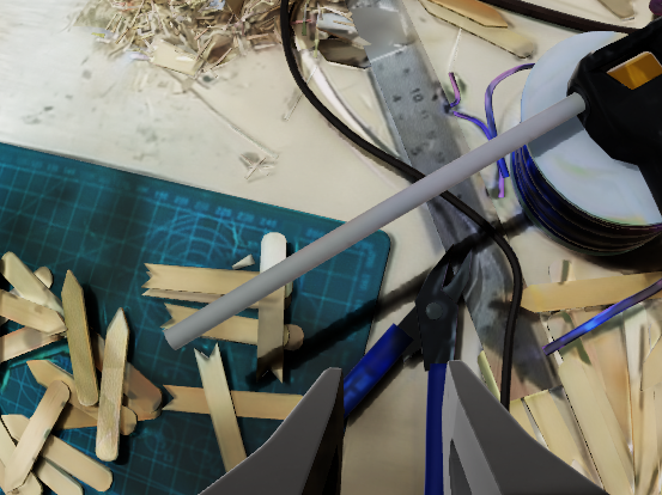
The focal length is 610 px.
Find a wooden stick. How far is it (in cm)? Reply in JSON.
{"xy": [89, 378], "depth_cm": 22.2}
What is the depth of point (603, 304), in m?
0.234
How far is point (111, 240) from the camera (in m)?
0.247
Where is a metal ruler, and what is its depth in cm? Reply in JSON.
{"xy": [382, 23], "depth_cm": 26.8}
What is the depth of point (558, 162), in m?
0.206
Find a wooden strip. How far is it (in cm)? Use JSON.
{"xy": [273, 347], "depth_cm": 22.7}
